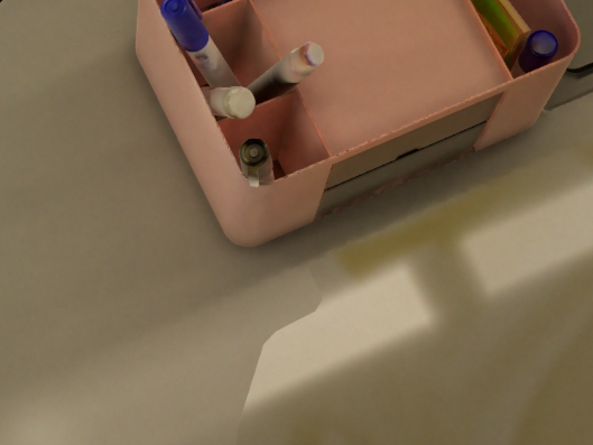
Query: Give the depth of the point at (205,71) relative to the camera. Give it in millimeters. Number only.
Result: 1001
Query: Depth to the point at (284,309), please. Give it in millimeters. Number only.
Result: 1039
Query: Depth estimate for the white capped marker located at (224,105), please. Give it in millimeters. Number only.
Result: 923
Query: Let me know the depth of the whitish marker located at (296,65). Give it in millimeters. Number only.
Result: 939
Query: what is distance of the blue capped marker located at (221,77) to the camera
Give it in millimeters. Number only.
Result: 1011
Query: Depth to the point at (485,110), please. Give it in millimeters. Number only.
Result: 1015
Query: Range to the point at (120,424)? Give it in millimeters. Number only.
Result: 1009
